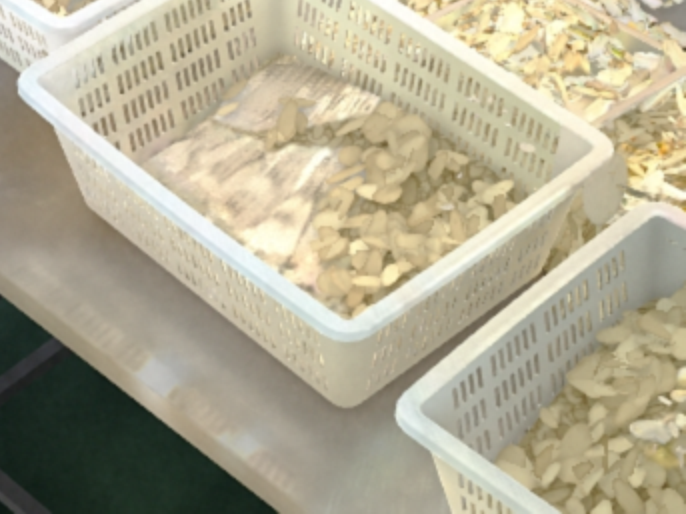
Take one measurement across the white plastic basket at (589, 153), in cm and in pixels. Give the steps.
Real size ≈ 53.6 cm
Edges: (136, 2), (504, 297)
Size in pixels = √((504 − 136)² + (297 − 2)²) = 472 px
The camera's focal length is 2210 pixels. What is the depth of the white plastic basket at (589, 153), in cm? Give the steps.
Distance from the camera = focal length × real size ÷ size in pixels = 2210 × 53.6 ÷ 472 = 251.0 cm
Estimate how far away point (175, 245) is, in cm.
239.9
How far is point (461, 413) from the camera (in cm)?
213.7
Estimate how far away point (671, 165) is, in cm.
234.7
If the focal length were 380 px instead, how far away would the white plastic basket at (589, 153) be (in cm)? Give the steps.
Distance from the camera = focal length × real size ÷ size in pixels = 380 × 53.6 ÷ 472 = 43.2 cm
